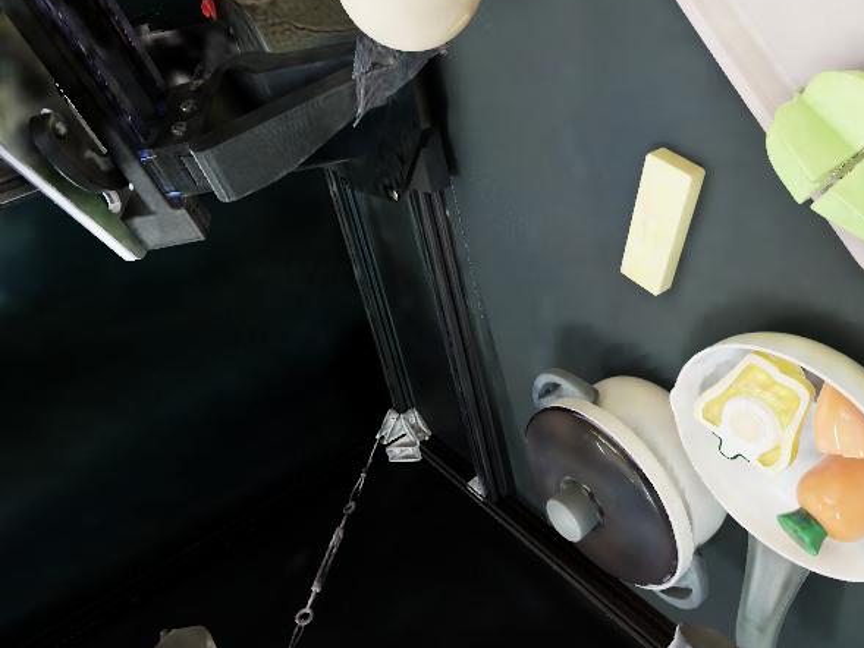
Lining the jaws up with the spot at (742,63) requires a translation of 4.5in to the right and 3.7in up.
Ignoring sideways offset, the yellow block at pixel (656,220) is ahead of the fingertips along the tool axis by 9.5in.
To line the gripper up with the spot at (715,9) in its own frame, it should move 4.1in to the right and 4.5in up.
